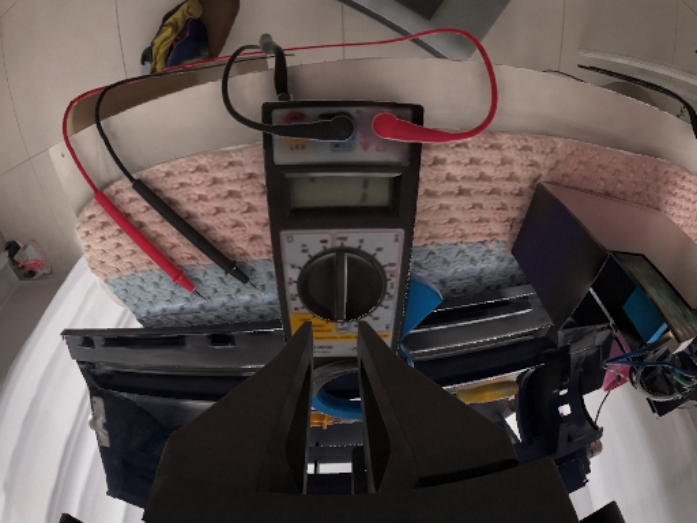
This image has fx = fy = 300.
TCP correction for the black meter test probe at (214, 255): 7.4 cm left, then 0.1 cm up.
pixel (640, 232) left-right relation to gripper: Right.
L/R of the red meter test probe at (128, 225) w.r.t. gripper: Left.
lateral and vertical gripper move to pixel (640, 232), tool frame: 18.3 cm right, then 3.8 cm up.
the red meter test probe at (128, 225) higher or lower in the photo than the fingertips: Higher.
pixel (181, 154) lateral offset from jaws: 8.5 cm left.
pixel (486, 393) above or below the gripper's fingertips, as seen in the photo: Below.
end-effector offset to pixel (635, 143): 21.4 cm right, then 9.1 cm up, then 6.0 cm forward.
